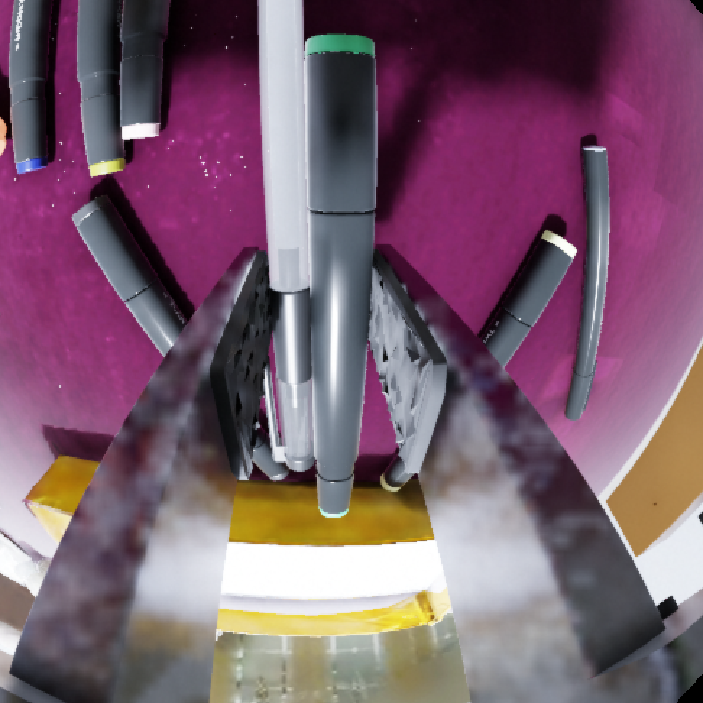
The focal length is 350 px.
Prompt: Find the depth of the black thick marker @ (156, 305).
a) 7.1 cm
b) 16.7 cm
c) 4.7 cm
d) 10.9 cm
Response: d

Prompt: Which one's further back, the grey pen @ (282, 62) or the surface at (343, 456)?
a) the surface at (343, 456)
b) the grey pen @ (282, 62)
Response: a

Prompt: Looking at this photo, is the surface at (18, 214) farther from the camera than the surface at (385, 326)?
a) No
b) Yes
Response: b

